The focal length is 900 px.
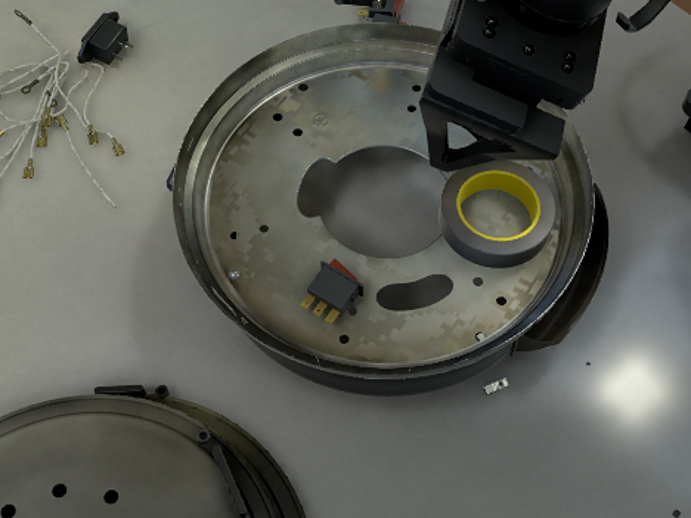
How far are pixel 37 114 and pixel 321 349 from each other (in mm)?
283

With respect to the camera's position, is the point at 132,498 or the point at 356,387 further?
the point at 356,387

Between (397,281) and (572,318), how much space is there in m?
0.099

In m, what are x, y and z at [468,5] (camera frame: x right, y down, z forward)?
(0.053, -0.109, 0.386)

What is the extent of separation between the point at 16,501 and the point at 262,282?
17.2 cm

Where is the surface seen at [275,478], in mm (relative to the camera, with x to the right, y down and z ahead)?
(-39, 121, 495)

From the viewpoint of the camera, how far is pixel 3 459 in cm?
48.1

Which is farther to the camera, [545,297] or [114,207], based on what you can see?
[114,207]

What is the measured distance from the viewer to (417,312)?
1.641 ft

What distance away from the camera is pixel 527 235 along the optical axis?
19.86 inches

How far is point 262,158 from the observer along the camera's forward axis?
0.551m

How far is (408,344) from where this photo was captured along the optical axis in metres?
0.490

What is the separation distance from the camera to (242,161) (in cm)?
54.9

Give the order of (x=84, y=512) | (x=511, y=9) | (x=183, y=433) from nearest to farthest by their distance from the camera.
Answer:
(x=511, y=9) → (x=84, y=512) → (x=183, y=433)

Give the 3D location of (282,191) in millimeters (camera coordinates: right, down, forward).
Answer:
(-38, -41, 539)

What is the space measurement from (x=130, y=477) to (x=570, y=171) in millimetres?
304

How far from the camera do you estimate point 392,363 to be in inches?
19.08

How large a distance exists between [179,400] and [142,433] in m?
0.031

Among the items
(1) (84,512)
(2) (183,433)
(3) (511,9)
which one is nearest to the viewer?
(3) (511,9)

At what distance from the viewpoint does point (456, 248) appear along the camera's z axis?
0.513 m

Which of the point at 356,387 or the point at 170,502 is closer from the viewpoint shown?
the point at 170,502

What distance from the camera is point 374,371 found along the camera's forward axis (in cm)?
46.9

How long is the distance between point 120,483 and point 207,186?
178 millimetres
